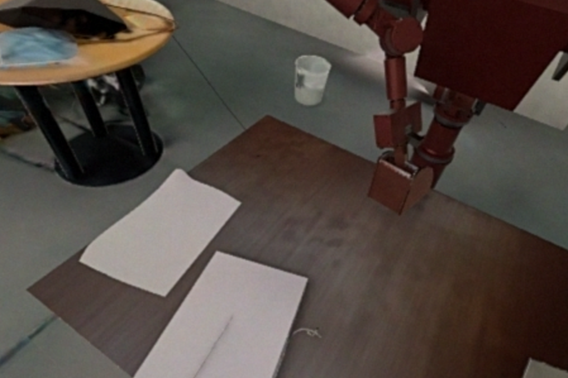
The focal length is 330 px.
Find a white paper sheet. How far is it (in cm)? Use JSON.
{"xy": [157, 245], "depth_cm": 74.4}
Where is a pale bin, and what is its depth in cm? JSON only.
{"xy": [309, 79], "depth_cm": 241.1}
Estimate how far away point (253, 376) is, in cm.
56.6
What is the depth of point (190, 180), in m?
0.889
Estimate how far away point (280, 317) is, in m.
0.644
